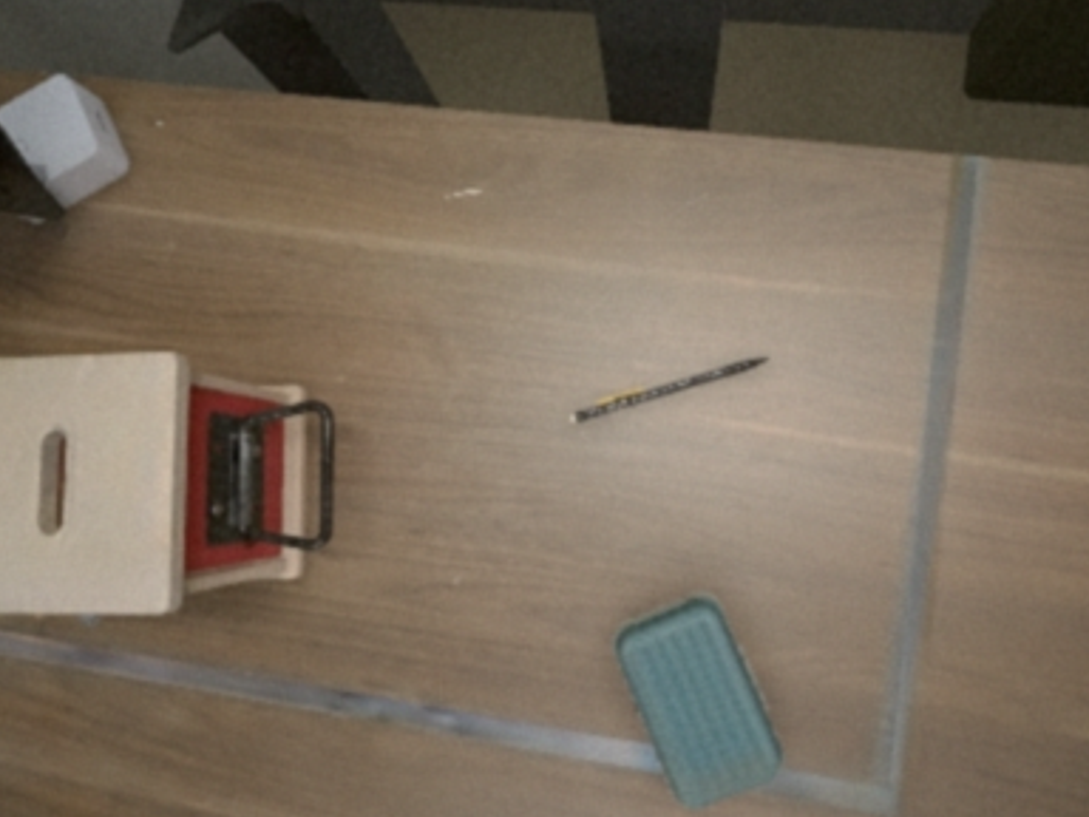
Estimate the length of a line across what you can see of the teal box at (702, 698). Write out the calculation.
Actual span ≈ 7.6 cm
Endpoints: (644, 723), (754, 677)
Span in the image = sqrt((754 - 644)^2 + (723 - 677)^2) = 119 px
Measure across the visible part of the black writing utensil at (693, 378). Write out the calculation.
Actual span ≈ 14.7 cm
Endpoints: (570, 417), (764, 357)
Span in the image = sqrt((764 - 570)^2 + (417 - 357)^2) = 203 px
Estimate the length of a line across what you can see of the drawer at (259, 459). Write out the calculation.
Actual span ≈ 11.3 cm
Endpoints: (259, 399), (259, 558)
Span in the image = 558 - 399 = 159 px
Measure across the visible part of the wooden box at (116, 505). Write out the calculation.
Actual span ≈ 14.7 cm
Endpoints: (115, 612), (119, 354)
Span in the image = sqrt((119 - 115)^2 + (612 - 354)^2) = 258 px
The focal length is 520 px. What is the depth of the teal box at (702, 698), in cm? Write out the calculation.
Depth = focal length * actual span / span in the image = 520 * 7.6 / 119 = 33.2 cm
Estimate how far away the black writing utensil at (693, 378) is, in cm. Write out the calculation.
Depth = focal length * actual span / span in the image = 520 * 14.7 / 203 = 37.7 cm
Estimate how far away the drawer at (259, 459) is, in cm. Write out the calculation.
Depth = focal length * actual span / span in the image = 520 * 11.3 / 159 = 37.0 cm
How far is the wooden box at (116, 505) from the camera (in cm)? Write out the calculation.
Depth = focal length * actual span / span in the image = 520 * 14.7 / 258 = 29.6 cm
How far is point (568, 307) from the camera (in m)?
0.396
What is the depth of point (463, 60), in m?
1.350
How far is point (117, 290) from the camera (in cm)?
42.8
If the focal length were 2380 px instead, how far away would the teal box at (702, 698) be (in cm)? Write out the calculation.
Depth = focal length * actual span / span in the image = 2380 * 7.6 / 119 = 152.0 cm
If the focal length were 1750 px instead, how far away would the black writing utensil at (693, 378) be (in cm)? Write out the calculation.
Depth = focal length * actual span / span in the image = 1750 * 14.7 / 203 = 126.7 cm
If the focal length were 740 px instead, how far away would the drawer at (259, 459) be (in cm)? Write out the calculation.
Depth = focal length * actual span / span in the image = 740 * 11.3 / 159 = 52.6 cm
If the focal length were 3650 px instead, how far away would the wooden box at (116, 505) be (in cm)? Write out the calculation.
Depth = focal length * actual span / span in the image = 3650 * 14.7 / 258 = 208.0 cm
